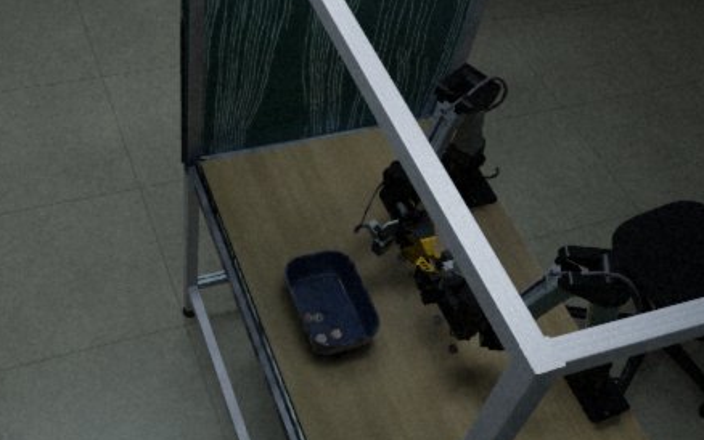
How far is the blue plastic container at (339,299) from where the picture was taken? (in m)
1.93 meters

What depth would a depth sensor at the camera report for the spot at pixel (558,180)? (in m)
3.38 meters

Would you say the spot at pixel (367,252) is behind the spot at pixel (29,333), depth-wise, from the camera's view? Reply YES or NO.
NO

